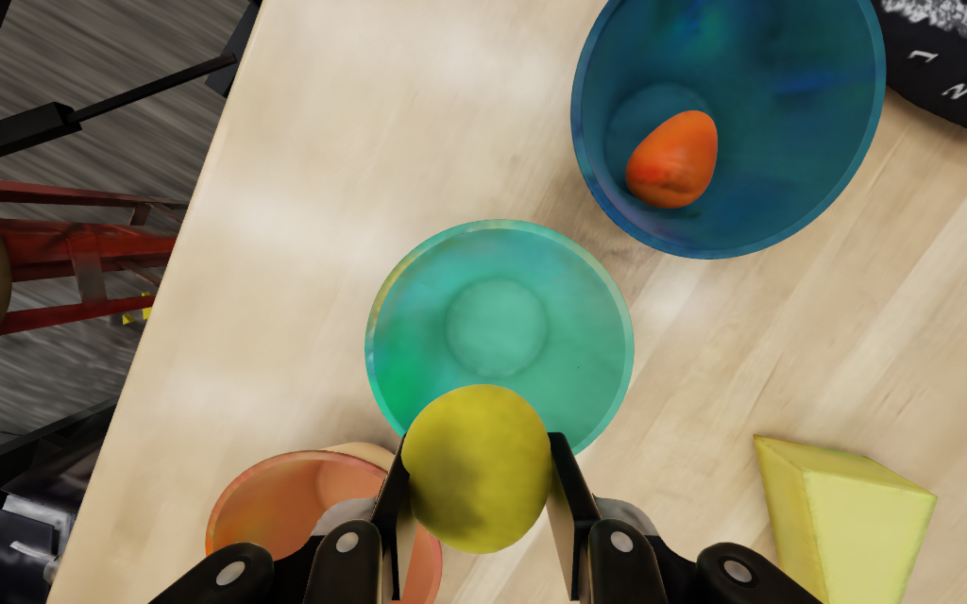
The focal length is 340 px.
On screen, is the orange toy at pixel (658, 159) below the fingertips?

No.

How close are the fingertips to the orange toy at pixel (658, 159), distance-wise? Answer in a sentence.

The orange toy at pixel (658, 159) lies roughly 14.3 centimetres from the fingertips.

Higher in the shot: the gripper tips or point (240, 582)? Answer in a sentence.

The gripper tips are higher in the shot.

